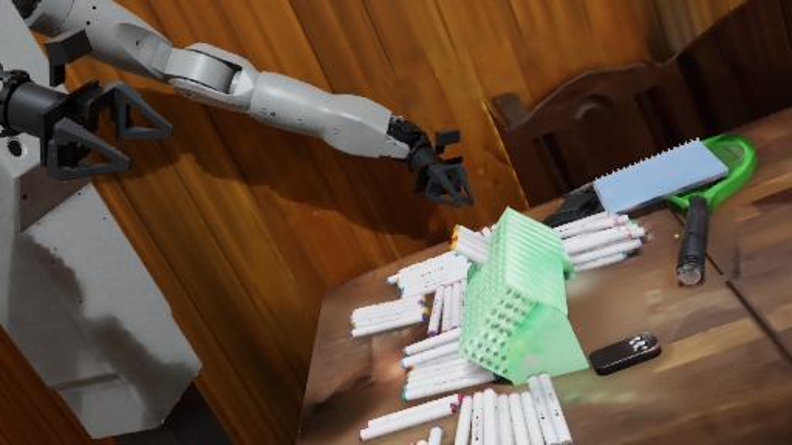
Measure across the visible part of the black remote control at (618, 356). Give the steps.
Actual size ≈ 9.2 cm
Edges: (592, 366), (658, 341)
Apparent size = √((658 - 592)² + (366 - 341)²) = 71 px
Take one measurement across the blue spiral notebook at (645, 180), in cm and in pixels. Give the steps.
Actual size ≈ 21.0 cm
Edges: (600, 198), (714, 155)
Apparent size = √((714 - 600)² + (198 - 155)²) = 122 px
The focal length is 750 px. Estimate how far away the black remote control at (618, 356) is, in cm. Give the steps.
Depth = focal length × actual size / apparent size = 750 × 9.2 / 71 = 97.2 cm
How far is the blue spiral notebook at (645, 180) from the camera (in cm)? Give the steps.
Depth = focal length × actual size / apparent size = 750 × 21.0 / 122 = 129.1 cm
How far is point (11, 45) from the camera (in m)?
1.086
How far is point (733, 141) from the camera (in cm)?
139.1
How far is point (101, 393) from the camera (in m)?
1.228
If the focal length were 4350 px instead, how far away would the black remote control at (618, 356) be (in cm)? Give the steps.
Depth = focal length × actual size / apparent size = 4350 × 9.2 / 71 = 563.7 cm
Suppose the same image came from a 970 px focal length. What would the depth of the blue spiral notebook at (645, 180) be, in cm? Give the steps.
Depth = focal length × actual size / apparent size = 970 × 21.0 / 122 = 167.0 cm
